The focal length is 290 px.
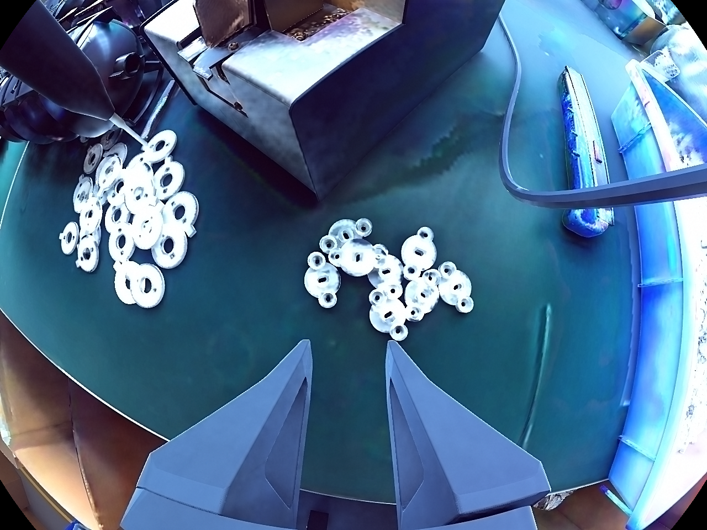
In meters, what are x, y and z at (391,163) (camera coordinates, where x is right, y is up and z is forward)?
(0.021, 0.058, 0.154)

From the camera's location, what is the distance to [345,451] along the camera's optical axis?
13.3cm

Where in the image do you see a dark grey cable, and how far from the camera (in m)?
[617, 191], 0.035 m

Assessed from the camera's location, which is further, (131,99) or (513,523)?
(131,99)

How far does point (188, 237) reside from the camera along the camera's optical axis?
5.87 inches

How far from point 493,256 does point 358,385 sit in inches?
4.01

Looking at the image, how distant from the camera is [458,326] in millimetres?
142

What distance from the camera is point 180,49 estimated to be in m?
0.082

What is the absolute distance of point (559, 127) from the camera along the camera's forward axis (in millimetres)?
160

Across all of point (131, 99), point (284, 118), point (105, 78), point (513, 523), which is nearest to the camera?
point (513, 523)

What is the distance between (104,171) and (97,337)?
0.122 meters

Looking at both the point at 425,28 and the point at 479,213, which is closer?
the point at 425,28

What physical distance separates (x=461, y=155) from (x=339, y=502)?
815mm

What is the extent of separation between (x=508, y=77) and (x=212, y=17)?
8.09 inches

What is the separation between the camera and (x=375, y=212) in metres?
0.150

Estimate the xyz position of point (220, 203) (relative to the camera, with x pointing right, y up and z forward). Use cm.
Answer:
(-7.8, 3.6, 15.1)

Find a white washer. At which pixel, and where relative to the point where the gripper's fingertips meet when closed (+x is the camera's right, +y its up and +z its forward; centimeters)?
(125,294), offset (-14.4, 1.6, 3.2)

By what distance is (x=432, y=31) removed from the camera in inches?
3.62

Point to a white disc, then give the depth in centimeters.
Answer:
[333, 285], 14.3 centimeters

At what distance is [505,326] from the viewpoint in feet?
0.465
